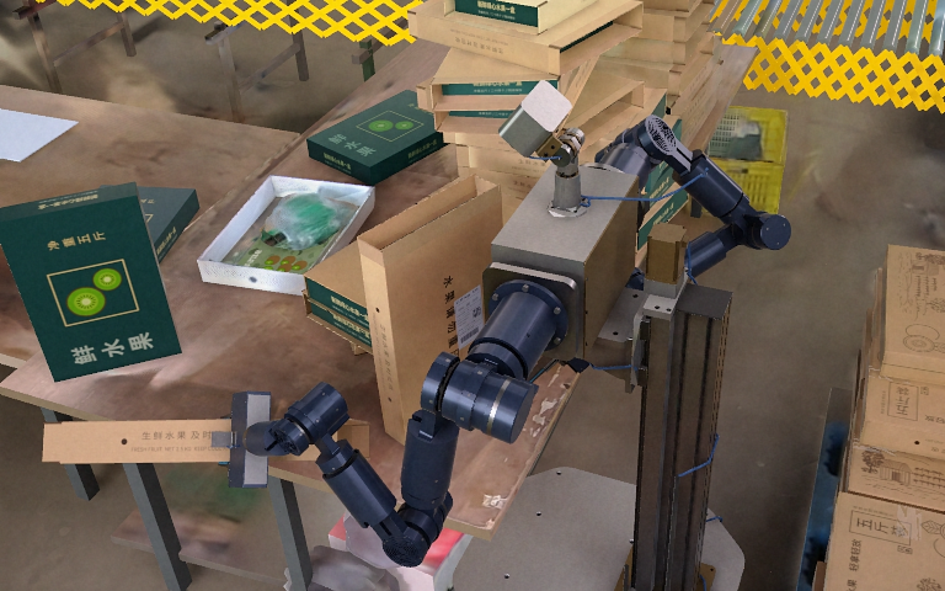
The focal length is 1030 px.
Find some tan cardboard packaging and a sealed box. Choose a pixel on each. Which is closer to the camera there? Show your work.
Tan cardboard packaging: at (142, 441), depth: about 180.8 cm
Sealed box: at (884, 482), depth: about 229.7 cm
Comparison: 180.8 < 229.7
Closer: tan cardboard packaging
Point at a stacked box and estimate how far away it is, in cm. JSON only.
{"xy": [442, 116], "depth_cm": 259.5}
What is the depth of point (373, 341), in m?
2.052
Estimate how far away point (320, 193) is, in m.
2.984
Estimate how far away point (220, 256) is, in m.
2.768
